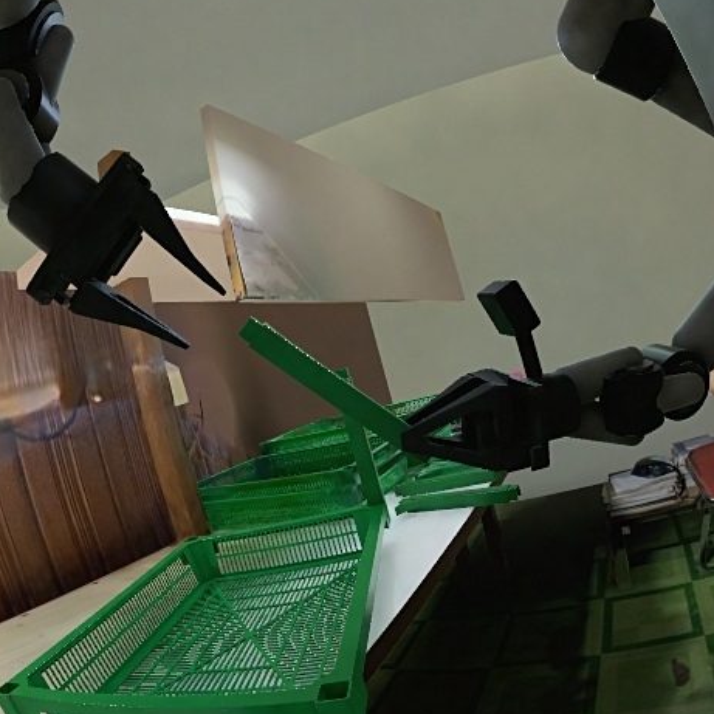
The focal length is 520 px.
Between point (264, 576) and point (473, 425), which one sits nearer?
point (473, 425)

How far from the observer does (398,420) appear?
381mm

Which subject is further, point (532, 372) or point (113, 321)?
point (532, 372)

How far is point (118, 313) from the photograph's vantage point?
28.0 cm

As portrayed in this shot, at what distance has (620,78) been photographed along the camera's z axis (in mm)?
394

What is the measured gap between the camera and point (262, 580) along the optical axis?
55.9cm

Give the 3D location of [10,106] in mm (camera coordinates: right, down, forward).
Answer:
(-211, -144, 234)

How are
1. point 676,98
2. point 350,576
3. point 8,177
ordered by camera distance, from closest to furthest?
point 8,177
point 676,98
point 350,576

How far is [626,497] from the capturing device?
137.3 cm

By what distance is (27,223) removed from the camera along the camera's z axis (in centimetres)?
26.2

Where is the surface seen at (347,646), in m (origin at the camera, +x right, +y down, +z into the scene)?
(-0.008, 0.172, 0.273)

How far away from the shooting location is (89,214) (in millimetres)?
262

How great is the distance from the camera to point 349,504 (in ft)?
2.327

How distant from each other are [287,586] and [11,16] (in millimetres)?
562

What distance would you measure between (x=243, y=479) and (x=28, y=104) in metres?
0.877

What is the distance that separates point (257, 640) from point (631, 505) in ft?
4.358

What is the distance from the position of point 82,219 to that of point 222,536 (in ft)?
1.477
